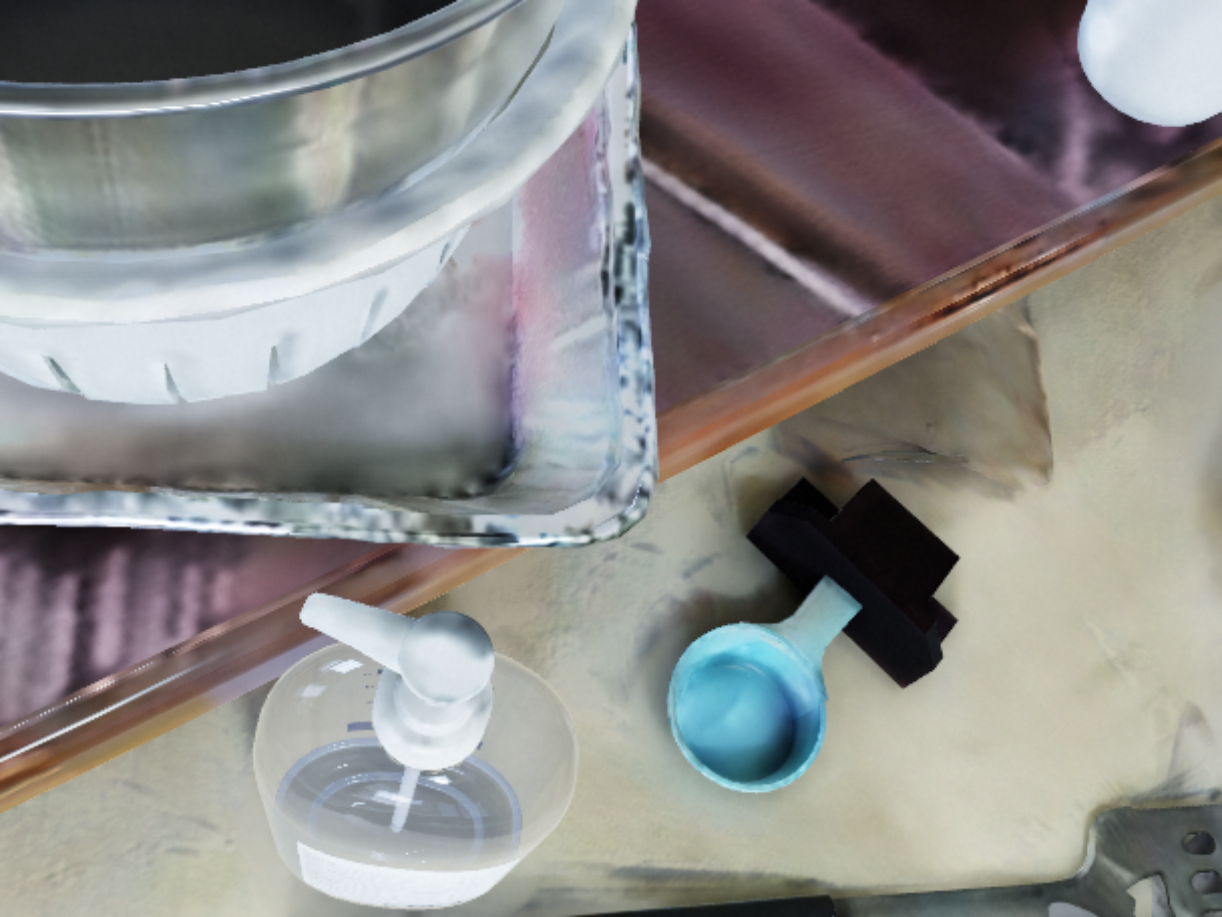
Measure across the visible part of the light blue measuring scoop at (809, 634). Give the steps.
Physical size ≈ 15.4 cm
Edges: (691, 764), (916, 517)
Size in the image = √((916 - 691)² + (764 - 517)²) = 334 px
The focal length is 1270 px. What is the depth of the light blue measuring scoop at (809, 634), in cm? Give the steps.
Depth = focal length × physical size / size in the image = 1270 × 15.4 / 334 = 58.6 cm
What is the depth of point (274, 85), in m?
0.22
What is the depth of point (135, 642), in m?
0.39
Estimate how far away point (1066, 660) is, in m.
0.62
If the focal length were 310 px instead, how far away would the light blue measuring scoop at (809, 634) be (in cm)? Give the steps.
Depth = focal length × physical size / size in the image = 310 × 15.4 / 334 = 14.3 cm
